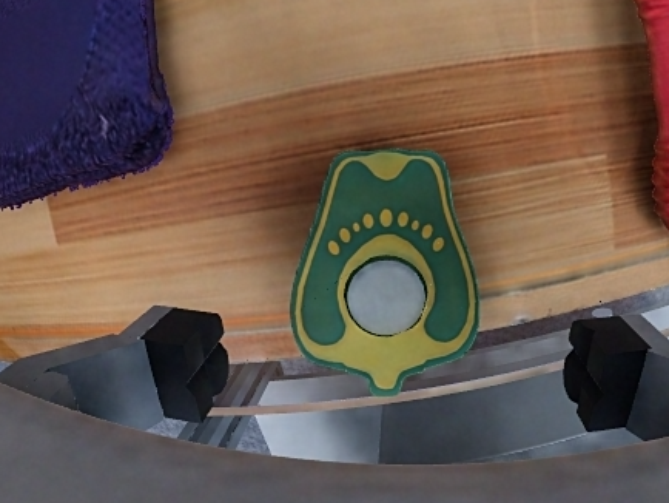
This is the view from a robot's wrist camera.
Answer this for the image: the point at (179, 408) closer to the camera than the green toy at (406, 312)?
[1] Yes [2] No
-> [1]
Let me know the depth of the point at (358, 192).
[1] 8.3 in [2] 4.0 in
-> [2]
How far does the point at (333, 213) lie from the point of view of this shot?
[1] 13.0 in [2] 7.3 in [3] 4.1 in
-> [3]
